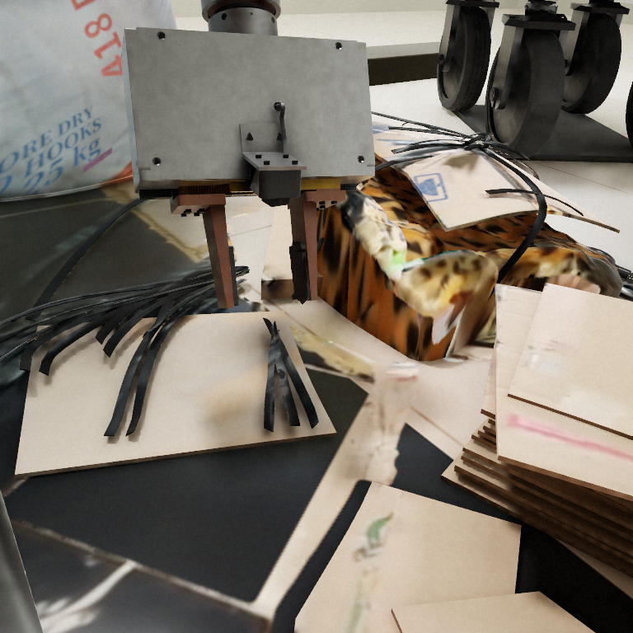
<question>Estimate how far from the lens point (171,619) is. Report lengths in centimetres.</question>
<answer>Roughly 29.6 centimetres.</answer>
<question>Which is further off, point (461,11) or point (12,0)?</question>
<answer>Point (461,11).</answer>
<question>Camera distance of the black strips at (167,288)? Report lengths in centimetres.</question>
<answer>Roughly 53.3 centimetres.</answer>
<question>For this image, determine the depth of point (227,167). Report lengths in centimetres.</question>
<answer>Roughly 34.6 centimetres.</answer>
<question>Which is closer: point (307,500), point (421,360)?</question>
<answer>Point (307,500).</answer>
